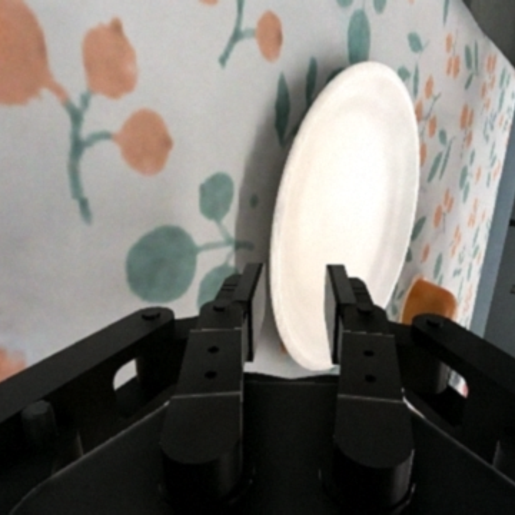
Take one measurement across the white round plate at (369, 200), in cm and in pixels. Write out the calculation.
Physical size ≈ 19.3 cm
Edge pixels: (313, 370), (375, 61)
Size in the image = √((375 - 313)² + (370 - 61)²) = 315 px
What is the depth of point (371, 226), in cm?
32.9
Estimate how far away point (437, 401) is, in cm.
11.3
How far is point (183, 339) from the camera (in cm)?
11.2
